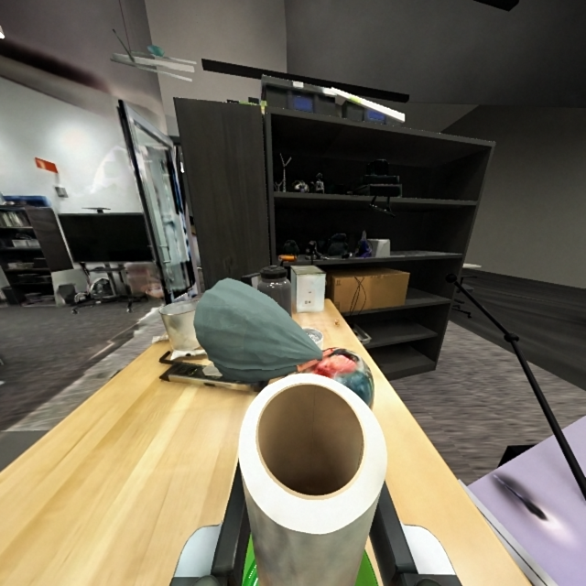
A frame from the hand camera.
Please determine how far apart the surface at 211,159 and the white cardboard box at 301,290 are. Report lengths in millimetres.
Approximately 783 millimeters.
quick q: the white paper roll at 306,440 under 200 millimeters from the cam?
yes
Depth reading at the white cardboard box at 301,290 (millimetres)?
The white cardboard box at 301,290 sits about 687 millimeters away.
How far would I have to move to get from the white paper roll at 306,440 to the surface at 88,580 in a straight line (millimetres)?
It's about 268 millimeters.
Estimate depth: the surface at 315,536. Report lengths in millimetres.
Somewhere near 46 millimeters.
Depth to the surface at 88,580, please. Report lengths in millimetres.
Looks like 165 millimeters.
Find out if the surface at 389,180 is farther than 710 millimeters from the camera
yes
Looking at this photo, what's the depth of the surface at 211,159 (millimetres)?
Approximately 877 millimeters.
